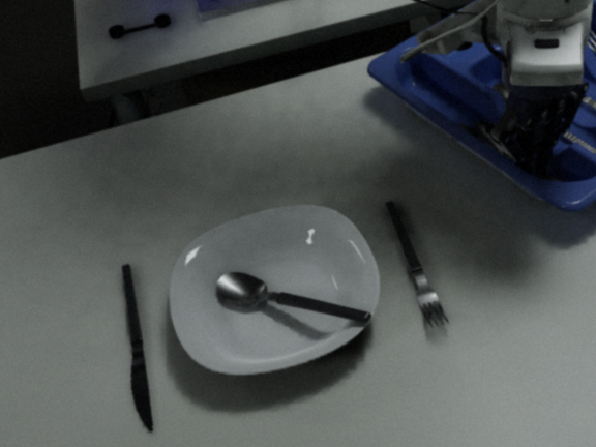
The distance from the black handled knife at (137, 349) to the black handled cutlery at (248, 296) is 0.13 metres.
In this image, the depth of the black handled cutlery at (248, 296) is roughly 1.05 metres.
The photo places the black handled knife at (137, 349) at a depth of 1.03 metres.
